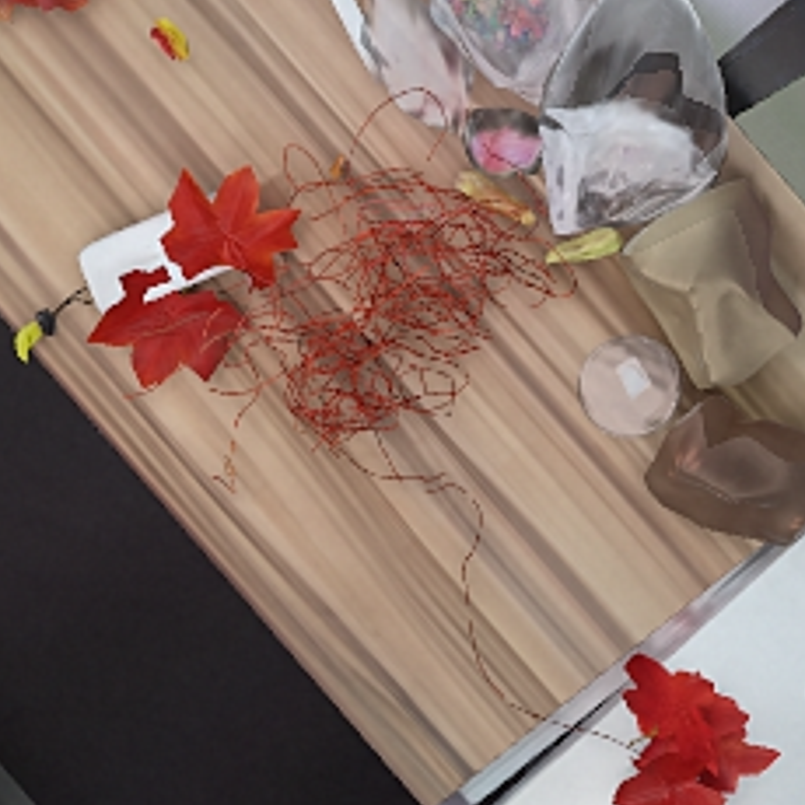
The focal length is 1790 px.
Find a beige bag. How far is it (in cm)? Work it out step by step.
Location: (694, 257)
Endpoints: (675, 208), (766, 360)
Apparent size = √((766 - 675)² + (360 - 208)²) = 177 px
Physical size ≈ 14.9 cm
Distance from the camera = focal length × physical size / apparent size = 1790 × 14.9 / 177 = 150.7 cm
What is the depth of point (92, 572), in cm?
241.7
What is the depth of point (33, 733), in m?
2.45
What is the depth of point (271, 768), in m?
2.41
